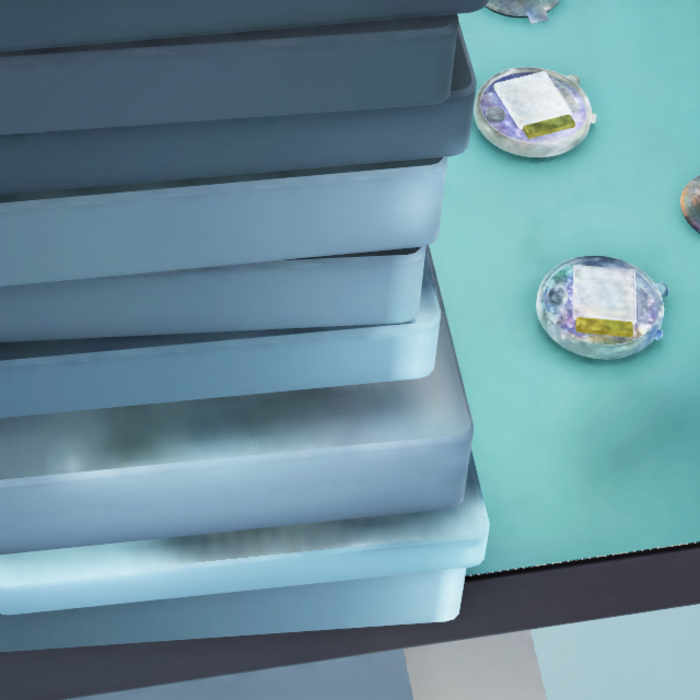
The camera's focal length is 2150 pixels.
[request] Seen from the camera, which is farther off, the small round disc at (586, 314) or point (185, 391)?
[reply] Farther: the small round disc at (586, 314)
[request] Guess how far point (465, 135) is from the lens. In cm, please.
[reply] Looks like 49.8 cm.
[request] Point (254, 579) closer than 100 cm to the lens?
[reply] Yes.
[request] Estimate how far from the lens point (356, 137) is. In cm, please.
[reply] Depth: 49.1 cm.
